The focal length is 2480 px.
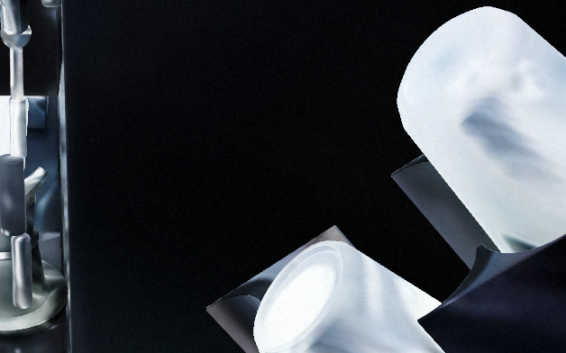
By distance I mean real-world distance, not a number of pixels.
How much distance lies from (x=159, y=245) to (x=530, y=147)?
1.534ft

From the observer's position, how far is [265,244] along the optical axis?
1408 mm

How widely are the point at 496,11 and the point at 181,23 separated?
368 mm

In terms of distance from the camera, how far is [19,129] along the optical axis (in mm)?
1377

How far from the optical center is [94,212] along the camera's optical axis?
54.48 inches

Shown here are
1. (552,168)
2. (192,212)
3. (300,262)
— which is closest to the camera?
(552,168)

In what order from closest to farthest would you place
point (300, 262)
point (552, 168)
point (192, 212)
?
1. point (552, 168)
2. point (300, 262)
3. point (192, 212)

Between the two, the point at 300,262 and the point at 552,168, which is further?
the point at 300,262

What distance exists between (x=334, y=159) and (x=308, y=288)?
0.344 m

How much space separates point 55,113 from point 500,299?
0.746 meters

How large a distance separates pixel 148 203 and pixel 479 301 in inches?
16.99

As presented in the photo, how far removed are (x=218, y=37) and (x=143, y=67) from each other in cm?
4.4

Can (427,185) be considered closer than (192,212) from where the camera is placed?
Yes

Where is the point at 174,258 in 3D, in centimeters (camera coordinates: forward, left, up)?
(140.8, 6.2, -4.7)

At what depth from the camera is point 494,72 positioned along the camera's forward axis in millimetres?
955

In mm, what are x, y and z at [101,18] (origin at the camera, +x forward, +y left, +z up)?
(1312, 96, 84)

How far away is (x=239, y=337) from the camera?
1114 mm

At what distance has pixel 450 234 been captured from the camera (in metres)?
1.092

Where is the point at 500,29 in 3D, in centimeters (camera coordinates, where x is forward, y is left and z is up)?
(96.5, -8.4, 5.7)

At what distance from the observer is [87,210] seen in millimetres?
1383

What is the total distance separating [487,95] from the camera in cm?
95.4

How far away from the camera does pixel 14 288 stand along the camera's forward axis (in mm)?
1423

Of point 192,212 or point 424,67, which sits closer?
point 424,67
